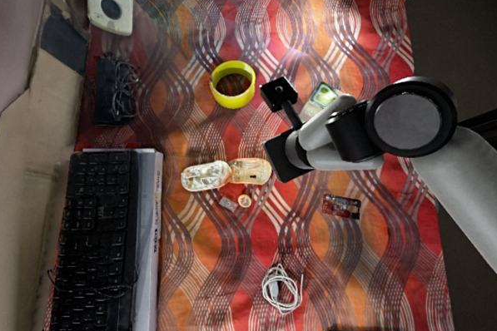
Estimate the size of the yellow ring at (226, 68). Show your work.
Actual span ≈ 9.9 cm
Opposite edges: (232, 60), (232, 107)
Apparent span = 107 - 60 = 47 px
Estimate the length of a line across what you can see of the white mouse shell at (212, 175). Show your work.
Actual span ≈ 10.4 cm
Opposite edges: (181, 182), (232, 171)
Apparent span = sqrt((232 - 181)^2 + (182 - 171)^2) = 52 px
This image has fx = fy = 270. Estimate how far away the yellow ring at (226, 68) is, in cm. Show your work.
Distance = focal length * actual span / apparent span = 270 * 9.9 / 47 = 56.9 cm
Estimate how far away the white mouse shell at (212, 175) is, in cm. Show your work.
Distance = focal length * actual span / apparent span = 270 * 10.4 / 52 = 54.0 cm
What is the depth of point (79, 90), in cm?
60.3
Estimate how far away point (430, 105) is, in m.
0.20
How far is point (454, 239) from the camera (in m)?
1.19
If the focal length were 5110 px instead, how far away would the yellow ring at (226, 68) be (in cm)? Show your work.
Distance = focal length * actual span / apparent span = 5110 * 9.9 / 47 = 1076.4 cm
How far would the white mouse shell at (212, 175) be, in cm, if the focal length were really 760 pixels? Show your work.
Distance = focal length * actual span / apparent span = 760 * 10.4 / 52 = 152.0 cm
